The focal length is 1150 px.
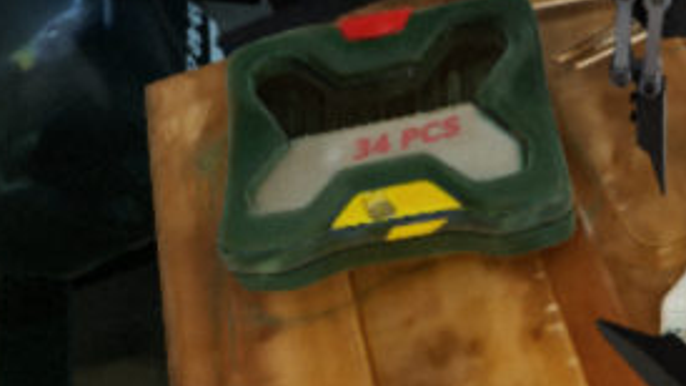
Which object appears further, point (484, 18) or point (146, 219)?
point (146, 219)

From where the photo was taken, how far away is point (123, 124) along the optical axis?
1.030 m

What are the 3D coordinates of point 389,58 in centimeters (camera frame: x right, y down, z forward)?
(2.5, -7.2, 61.2)

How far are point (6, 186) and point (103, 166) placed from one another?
8.9 cm

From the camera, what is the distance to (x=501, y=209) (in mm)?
536

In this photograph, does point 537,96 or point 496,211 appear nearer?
point 496,211

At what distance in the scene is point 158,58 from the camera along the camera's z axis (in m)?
1.070

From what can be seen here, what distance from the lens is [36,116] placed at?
1.002m

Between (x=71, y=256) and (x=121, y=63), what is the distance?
23.6 cm

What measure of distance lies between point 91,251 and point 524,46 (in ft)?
2.217

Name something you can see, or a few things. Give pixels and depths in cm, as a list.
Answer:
- green tool case (409, 149): 57.9 cm
- black bag (53, 141): 102.7 cm

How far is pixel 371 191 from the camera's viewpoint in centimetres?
56.2

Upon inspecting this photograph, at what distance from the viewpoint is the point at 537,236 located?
1.814 ft

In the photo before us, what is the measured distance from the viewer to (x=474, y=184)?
1.800 feet

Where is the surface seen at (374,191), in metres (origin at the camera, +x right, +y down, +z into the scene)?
(0.015, -0.001, 0.561)

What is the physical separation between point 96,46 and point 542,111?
0.547m

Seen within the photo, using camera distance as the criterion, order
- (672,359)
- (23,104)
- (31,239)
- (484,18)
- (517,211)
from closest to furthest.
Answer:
(672,359)
(517,211)
(484,18)
(23,104)
(31,239)

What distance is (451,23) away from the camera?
24.32 inches
